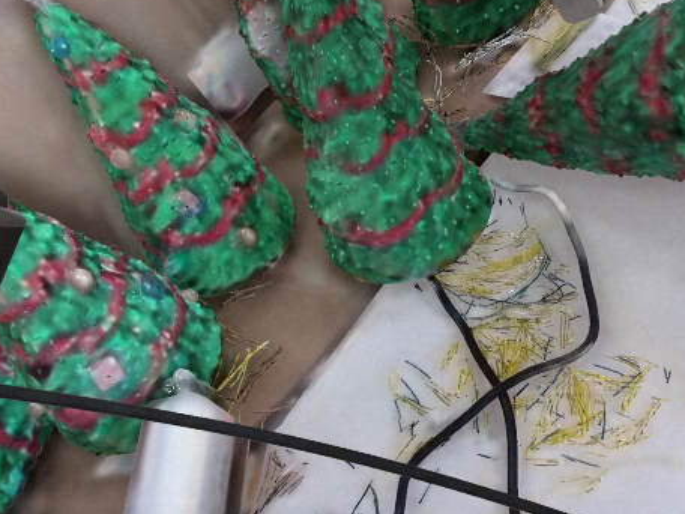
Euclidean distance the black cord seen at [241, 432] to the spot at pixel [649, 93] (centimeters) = 24.7
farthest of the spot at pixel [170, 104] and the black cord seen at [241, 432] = spot at pixel [170, 104]
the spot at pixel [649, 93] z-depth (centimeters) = 32.9
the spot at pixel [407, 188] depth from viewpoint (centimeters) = 37.3
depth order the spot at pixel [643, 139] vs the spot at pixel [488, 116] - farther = spot at pixel [488, 116]
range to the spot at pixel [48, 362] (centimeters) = 37.4
